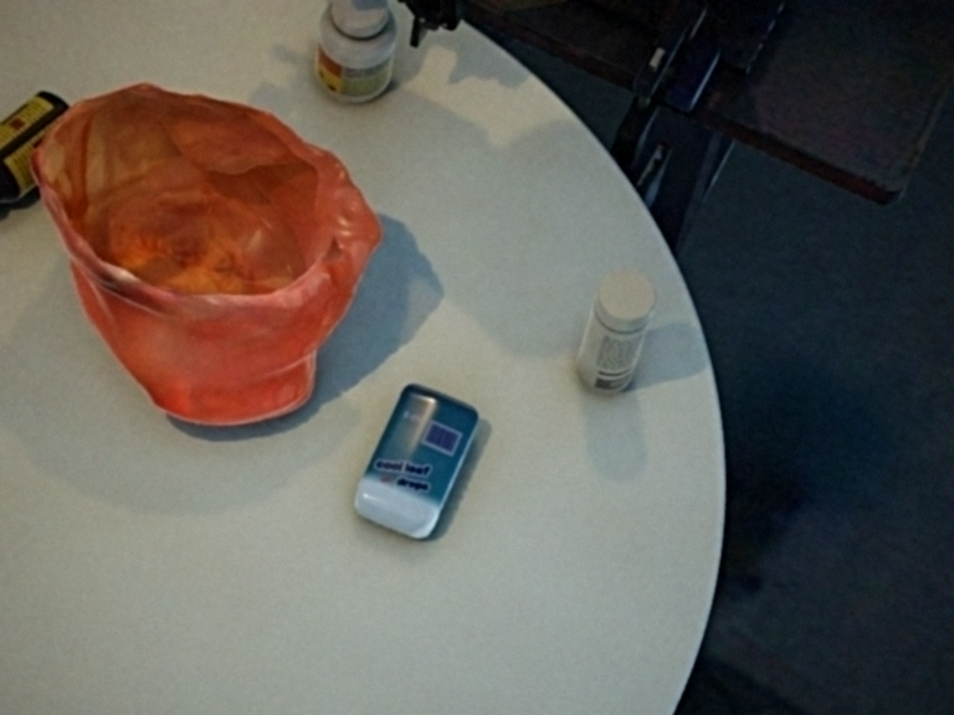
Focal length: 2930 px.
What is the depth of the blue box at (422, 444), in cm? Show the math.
Real span ≈ 10.5 cm
Edge pixels: (386, 527), (445, 394)
Span in pixels = sqrt((445 - 386)^2 + (527 - 394)^2) = 145 px
Distance from the camera = focal length * real span / span in pixels = 2930 * 10.5 / 145 = 212.2 cm
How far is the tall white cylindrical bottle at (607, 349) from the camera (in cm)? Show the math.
Real span ≈ 4.1 cm
Edge pixels: (582, 342), (637, 359)
Span in pixels = sqrt((637 - 582)^2 + (359 - 342)^2) = 58 px
Distance from the camera = focal length * real span / span in pixels = 2930 * 4.1 / 58 = 207.1 cm
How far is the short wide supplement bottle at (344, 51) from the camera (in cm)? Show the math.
Real span ≈ 5.7 cm
Edge pixels: (316, 48), (392, 58)
Span in pixels = sqrt((392 - 316)^2 + (58 - 48)^2) = 77 px
Distance from the camera = focal length * real span / span in pixels = 2930 * 5.7 / 77 = 216.9 cm
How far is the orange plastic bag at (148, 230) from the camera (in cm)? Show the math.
Real span ≈ 23.0 cm
Edge pixels: (35, 179), (341, 318)
Span in pixels = sqrt((341 - 35)^2 + (318 - 179)^2) = 336 px
Distance from the camera = focal length * real span / span in pixels = 2930 * 23.0 / 336 = 200.6 cm
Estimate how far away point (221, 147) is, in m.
2.08
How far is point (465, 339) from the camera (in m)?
2.15
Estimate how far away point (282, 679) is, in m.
2.01
